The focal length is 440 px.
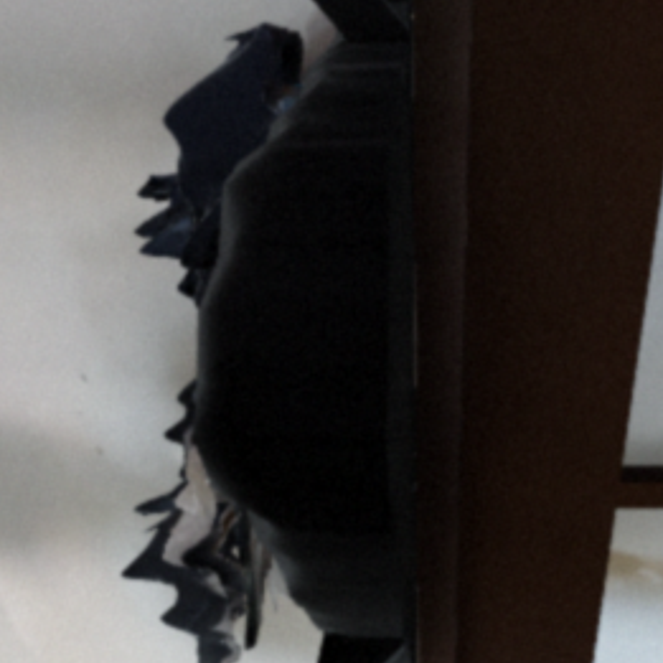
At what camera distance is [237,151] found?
0.36m

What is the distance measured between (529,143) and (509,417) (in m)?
0.11

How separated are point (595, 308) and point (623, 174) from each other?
0.169ft

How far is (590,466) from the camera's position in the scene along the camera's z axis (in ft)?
0.58

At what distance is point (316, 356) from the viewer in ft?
0.12

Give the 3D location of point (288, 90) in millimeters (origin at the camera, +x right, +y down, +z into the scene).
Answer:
(-23, -174, 344)

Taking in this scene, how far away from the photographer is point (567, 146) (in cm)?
15.0

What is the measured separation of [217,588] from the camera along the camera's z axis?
16.91 inches

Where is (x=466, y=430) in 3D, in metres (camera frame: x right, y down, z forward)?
(0.062, 0.044, 0.187)

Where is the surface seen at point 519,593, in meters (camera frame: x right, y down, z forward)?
(0.096, 0.132, 0.202)

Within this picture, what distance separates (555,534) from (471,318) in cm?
11.5

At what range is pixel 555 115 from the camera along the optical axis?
149 millimetres

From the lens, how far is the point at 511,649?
211 millimetres

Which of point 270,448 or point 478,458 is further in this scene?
point 478,458

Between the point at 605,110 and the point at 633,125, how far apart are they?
12 mm

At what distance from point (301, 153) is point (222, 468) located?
0.112ft

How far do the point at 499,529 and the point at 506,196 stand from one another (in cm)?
15.1

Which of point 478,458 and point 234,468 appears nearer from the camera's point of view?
point 234,468

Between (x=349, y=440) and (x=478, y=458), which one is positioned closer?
(x=349, y=440)

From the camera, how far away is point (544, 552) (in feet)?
0.63

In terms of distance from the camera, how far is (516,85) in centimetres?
15.0
